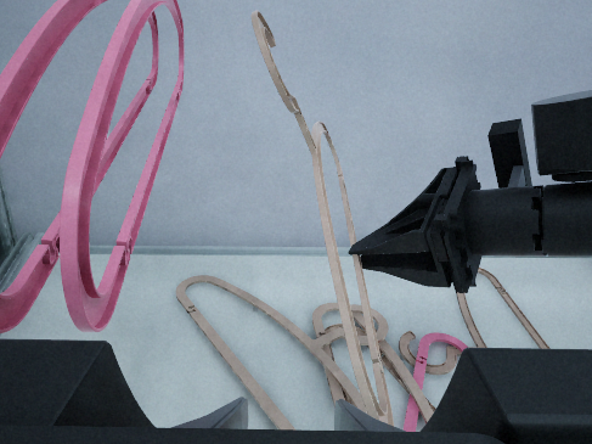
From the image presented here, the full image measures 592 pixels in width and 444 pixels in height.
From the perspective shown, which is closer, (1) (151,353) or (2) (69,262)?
(2) (69,262)

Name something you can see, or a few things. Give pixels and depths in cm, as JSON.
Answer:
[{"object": "beige hanger", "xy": [371, 408], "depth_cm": 22.5}, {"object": "pink hanger", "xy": [421, 365], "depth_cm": 56.8}]

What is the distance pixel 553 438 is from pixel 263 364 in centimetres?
54.0

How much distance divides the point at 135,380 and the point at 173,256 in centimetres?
25.5

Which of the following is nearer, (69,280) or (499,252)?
(69,280)

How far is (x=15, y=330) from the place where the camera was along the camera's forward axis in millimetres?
549

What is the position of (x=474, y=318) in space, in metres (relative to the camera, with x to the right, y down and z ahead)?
(0.278, 0.150, 0.684)

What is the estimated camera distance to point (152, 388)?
500 mm

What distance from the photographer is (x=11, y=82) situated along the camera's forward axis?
0.15 m

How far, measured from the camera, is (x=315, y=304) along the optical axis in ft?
2.18

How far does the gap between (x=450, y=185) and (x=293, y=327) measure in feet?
1.00

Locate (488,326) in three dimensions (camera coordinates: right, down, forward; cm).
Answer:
(29.3, 16.0, 67.0)

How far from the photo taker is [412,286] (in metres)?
0.74

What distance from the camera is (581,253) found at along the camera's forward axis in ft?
1.06

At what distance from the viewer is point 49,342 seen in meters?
0.05

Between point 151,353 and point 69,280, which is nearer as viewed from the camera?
point 69,280

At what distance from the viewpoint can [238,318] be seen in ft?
2.03

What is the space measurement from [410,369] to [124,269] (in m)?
0.47
